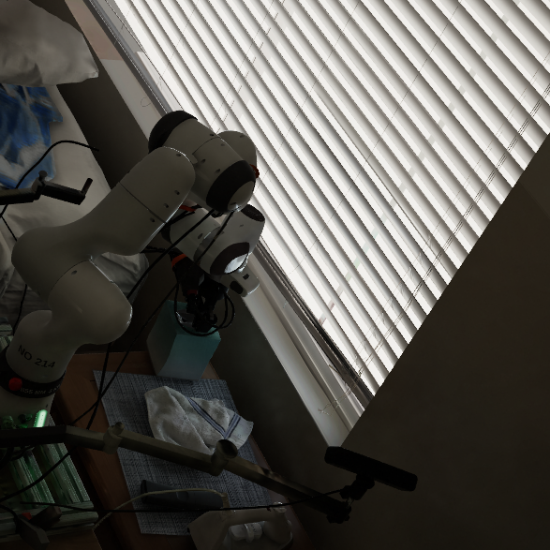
1. Range to the white pillow at (18,47)?
3.5 m.
2. Range to point (92,311)?
2.4 m.
3. Range to point (96,354)?
3.1 m.
4. Range to point (94,154)?
3.9 m.
5. Range to point (451,308)?
2.7 m.
6. Range to point (471,264)?
2.7 m.
